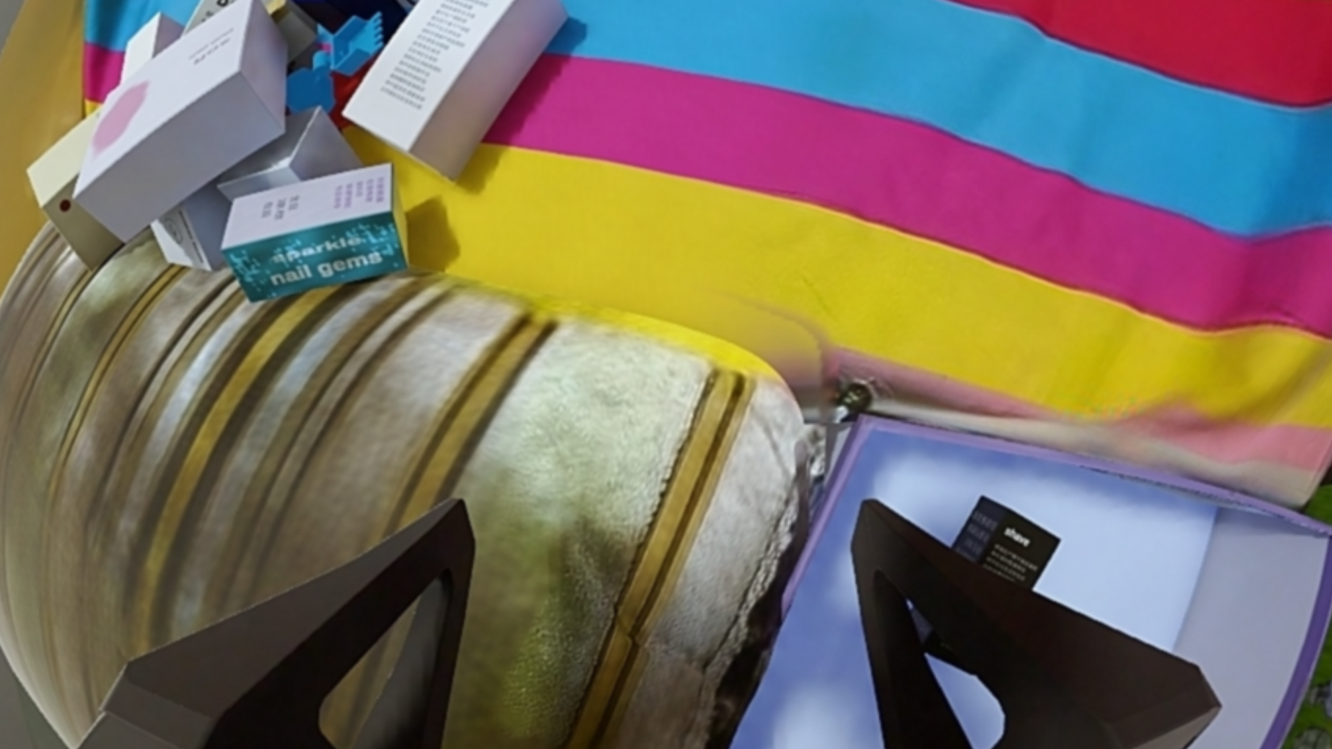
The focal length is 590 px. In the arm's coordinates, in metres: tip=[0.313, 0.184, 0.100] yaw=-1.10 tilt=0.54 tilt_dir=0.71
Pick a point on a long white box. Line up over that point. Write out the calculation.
Long white box: at (450, 43)
Where the gripper would land: (691, 483)
Gap right in the picture ≈ -0.084 m
Gap up in the picture ≈ 0.150 m
Picture right, in the arm's axes = (cos(yaw), sin(yaw)) = (cos(-1.10), sin(-1.10)) = (0.454, -0.891)
Picture up, in the arm's axes = (-sin(yaw), cos(yaw)) = (0.891, 0.454)
Move = gap right × picture right + gap up × picture up = -0.084 × (0.454, -0.891) + 0.150 × (0.891, 0.454) = (0.096, 0.143) m
Goal = tip + move = (0.313, 0.184) + (0.096, 0.143) = (0.409, 0.327) m
Length of the move = √(0.096² + 0.143²) = 0.172 m
Lined up already (within 0.02 m)? 0.172 ≥ 0.02, so no
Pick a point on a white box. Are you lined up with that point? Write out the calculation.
White box: at (217, 70)
Where the gripper would land: (691, 483)
Gap right in the picture ≈ -0.153 m
Gap up in the picture ≈ 0.133 m
Picture right, in the arm's axes = (cos(yaw), sin(yaw)) = (cos(-1.10), sin(-1.10)) = (0.454, -0.891)
Picture up, in the arm's axes = (-sin(yaw), cos(yaw)) = (0.891, 0.454)
Move = gap right × picture right + gap up × picture up = -0.153 × (0.454, -0.891) + 0.133 × (0.891, 0.454) = (0.049, 0.197) m
Goal = tip + move = (0.313, 0.184) + (0.049, 0.197) = (0.362, 0.381) m
Length of the move = √(0.049² + 0.197²) = 0.203 m
Lined up (within 0.02 m)? 0.203 ≥ 0.02, so no
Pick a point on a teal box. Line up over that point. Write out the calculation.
Teal box: at (257, 236)
Where the gripper would land: (691, 483)
Gap right in the picture ≈ -0.147 m
Gap up in the picture ≈ 0.078 m
Picture right, in the arm's axes = (cos(yaw), sin(yaw)) = (cos(-1.10), sin(-1.10)) = (0.454, -0.891)
Picture up, in the arm's axes = (-sin(yaw), cos(yaw)) = (0.891, 0.454)
Move = gap right × picture right + gap up × picture up = -0.147 × (0.454, -0.891) + 0.078 × (0.891, 0.454) = (0.003, 0.166) m
Goal = tip + move = (0.313, 0.184) + (0.003, 0.166) = (0.316, 0.350) m
Length of the move = √(0.003² + 0.166²) = 0.166 m
Lined up already (within 0.02 m)? 0.166 ≥ 0.02, so no
